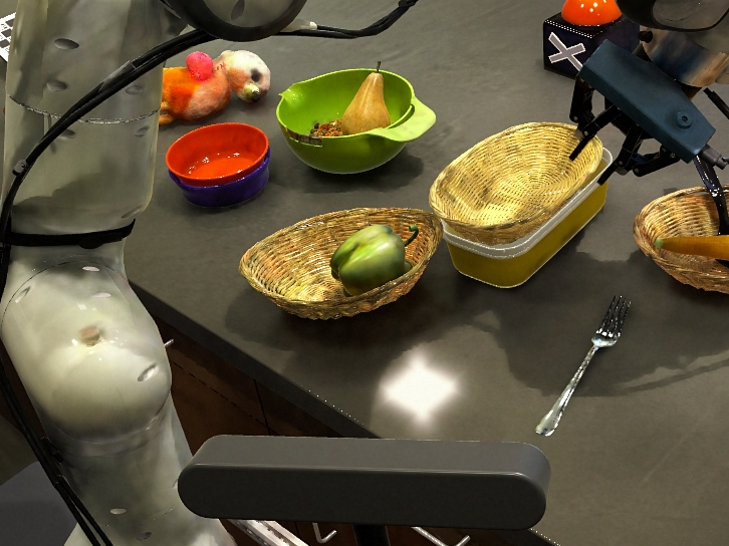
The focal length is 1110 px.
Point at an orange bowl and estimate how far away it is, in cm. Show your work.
Location: (226, 144)
Endpoints: (167, 167), (268, 142)
Size in pixels = √((268 - 167)² + (167 - 142)²) = 104 px
Real size ≈ 13.8 cm
Depth = focal length · real size / size in pixels = 1110 · 13.8 / 104 = 147.3 cm
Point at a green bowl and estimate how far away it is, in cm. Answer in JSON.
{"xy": [303, 112], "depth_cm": 155.5}
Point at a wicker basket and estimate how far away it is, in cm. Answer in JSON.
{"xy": [502, 164], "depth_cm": 134.6}
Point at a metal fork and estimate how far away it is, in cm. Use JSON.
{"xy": [543, 428], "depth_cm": 109.0}
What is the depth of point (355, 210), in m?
1.320
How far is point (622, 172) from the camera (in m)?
1.172
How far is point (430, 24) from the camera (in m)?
1.850
